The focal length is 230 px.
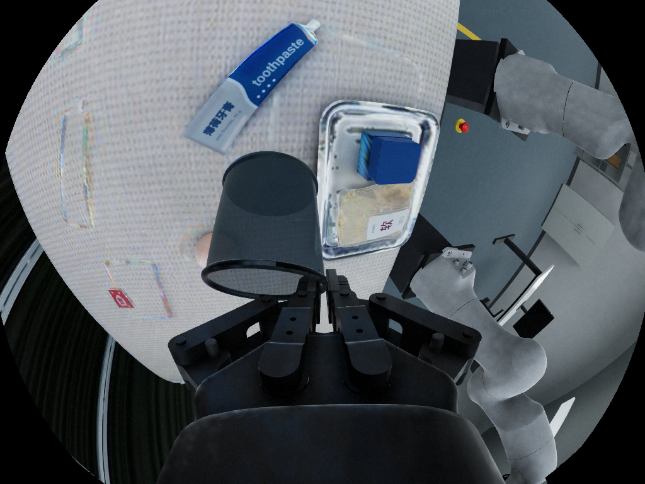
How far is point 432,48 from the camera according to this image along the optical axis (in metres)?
0.21

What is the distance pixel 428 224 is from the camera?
2.090 feet

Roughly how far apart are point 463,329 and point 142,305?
1.641 ft

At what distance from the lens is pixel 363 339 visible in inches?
2.78

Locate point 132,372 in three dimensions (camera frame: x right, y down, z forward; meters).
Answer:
(-0.778, 0.536, 0.589)

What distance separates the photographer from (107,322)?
33.4 cm

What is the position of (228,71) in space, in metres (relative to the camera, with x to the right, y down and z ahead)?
(-0.100, -0.182, 0.181)

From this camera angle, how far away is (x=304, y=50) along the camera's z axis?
0.559ft

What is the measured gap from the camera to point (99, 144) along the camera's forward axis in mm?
163

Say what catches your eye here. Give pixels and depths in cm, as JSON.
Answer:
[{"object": "blue box", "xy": [395, 159], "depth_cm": 25.2}, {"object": "black mesh pen cup", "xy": [252, 254], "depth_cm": 11.6}]

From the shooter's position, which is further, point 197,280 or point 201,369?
point 197,280

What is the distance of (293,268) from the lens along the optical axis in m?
0.12

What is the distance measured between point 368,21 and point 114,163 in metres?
0.35

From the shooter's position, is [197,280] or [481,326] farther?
[481,326]

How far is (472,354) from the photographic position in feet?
0.22

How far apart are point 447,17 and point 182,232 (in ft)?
1.65

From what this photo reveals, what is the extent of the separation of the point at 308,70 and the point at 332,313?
0.816ft
